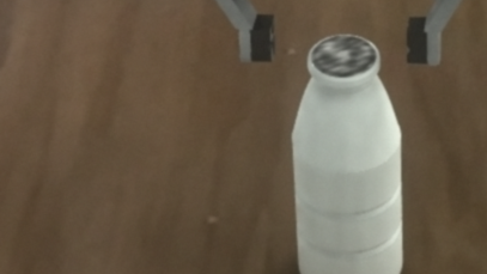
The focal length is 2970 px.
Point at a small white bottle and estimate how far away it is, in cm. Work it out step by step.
Position in the image: (334, 104)
Edge pixels: (294, 169), (400, 167)
Apparent size = √((400 − 294)² + (169 − 167)²) = 106 px
True size ≈ 5.0 cm
Distance from the camera = focal length × true size ÷ apparent size = 2970 × 5.0 ÷ 106 = 140.1 cm
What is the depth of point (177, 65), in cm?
157.3
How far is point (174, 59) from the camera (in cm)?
157.7
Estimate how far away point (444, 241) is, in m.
1.471
